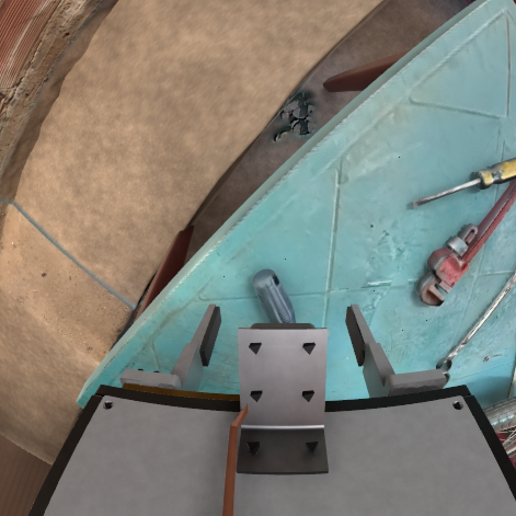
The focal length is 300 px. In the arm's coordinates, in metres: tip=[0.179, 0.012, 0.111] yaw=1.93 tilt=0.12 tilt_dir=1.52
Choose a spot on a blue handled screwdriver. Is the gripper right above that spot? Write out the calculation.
Blue handled screwdriver: at (267, 282)
Where the gripper would land: (273, 259)
Error right in the picture ~ -0.007 m
Error up in the picture ~ -0.007 m
Picture right, in the arm's axes = (cos(yaw), sin(yaw)) = (cos(1.93), sin(1.93)) = (-0.352, 0.936)
Picture up, in the arm's axes = (-sin(yaw), cos(yaw)) = (-0.936, -0.352)
Move = error right * picture right + error up * picture up = -0.007 * (-0.352, 0.936) + (-0.007) * (-0.936, -0.352) = (0.009, -0.004) m
Goal = tip + move = (0.179, 0.012) + (0.009, -0.004) = (0.188, 0.008) m
Length of the move = sqrt(0.009**2 + (-0.004)**2) = 0.010 m
Lined up (within 0.02 m)? 0.010 < 0.02, so yes
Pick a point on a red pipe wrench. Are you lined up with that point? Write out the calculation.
Red pipe wrench: at (455, 258)
Where the gripper would land: (273, 259)
Error right in the picture ~ 0.178 m
Error up in the picture ~ 0.000 m
Picture right, in the arm's axes = (cos(yaw), sin(yaw)) = (cos(1.93), sin(1.93)) = (-0.352, 0.936)
Picture up, in the arm's axes = (-sin(yaw), cos(yaw)) = (-0.936, -0.352)
Move = error right * picture right + error up * picture up = 0.178 * (-0.352, 0.936) + 0.000 * (-0.936, -0.352) = (-0.063, 0.167) m
Goal = tip + move = (0.179, 0.012) + (-0.063, 0.167) = (0.116, 0.179) m
Length of the move = sqrt((-0.063)**2 + 0.167**2) = 0.178 m
Lined up (within 0.02 m)? 0.178 >= 0.02, so no
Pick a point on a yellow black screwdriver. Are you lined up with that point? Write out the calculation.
Yellow black screwdriver: at (511, 169)
Where the gripper would land: (273, 259)
Error right in the picture ~ 0.233 m
Error up in the picture ~ 0.095 m
Picture right, in the arm's axes = (cos(yaw), sin(yaw)) = (cos(1.93), sin(1.93)) = (-0.352, 0.936)
Picture up, in the arm's axes = (-sin(yaw), cos(yaw)) = (-0.936, -0.352)
Move = error right * picture right + error up * picture up = 0.233 * (-0.352, 0.936) + 0.095 * (-0.936, -0.352) = (-0.171, 0.185) m
Goal = tip + move = (0.179, 0.012) + (-0.171, 0.185) = (0.008, 0.197) m
Length of the move = sqrt((-0.171)**2 + 0.185**2) = 0.252 m
Lined up (within 0.02 m)? 0.252 >= 0.02, so no
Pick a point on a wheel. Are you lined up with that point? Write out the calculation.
Wheel: at (505, 412)
Where the gripper would land: (273, 259)
Error right in the picture ~ 0.329 m
Error up in the picture ~ -0.229 m
Picture right, in the arm's axes = (cos(yaw), sin(yaw)) = (cos(1.93), sin(1.93)) = (-0.352, 0.936)
Picture up, in the arm's axes = (-sin(yaw), cos(yaw)) = (-0.936, -0.352)
Move = error right * picture right + error up * picture up = 0.329 * (-0.352, 0.936) + (-0.229) * (-0.936, -0.352) = (0.099, 0.389) m
Goal = tip + move = (0.179, 0.012) + (0.099, 0.389) = (0.278, 0.401) m
Length of the move = sqrt(0.099**2 + 0.389**2) = 0.401 m
Lined up (within 0.02 m)? 0.401 >= 0.02, so no
